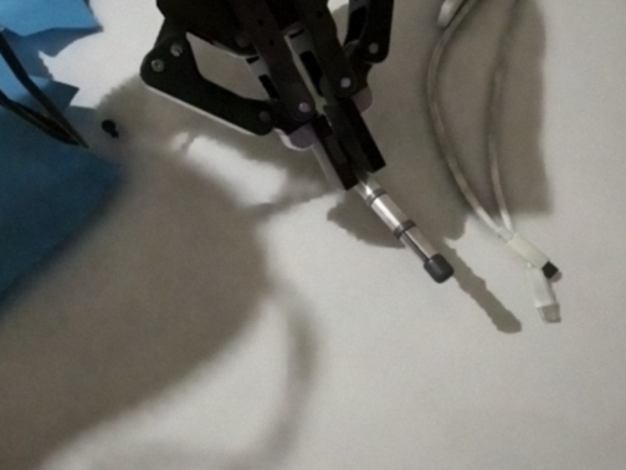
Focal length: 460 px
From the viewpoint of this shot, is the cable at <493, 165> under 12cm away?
Nope
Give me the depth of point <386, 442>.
23.7cm, roughly.
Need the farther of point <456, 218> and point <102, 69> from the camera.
point <102, 69>
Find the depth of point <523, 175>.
Somewhere near 28.6cm.
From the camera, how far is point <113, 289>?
Close to 27.7cm.
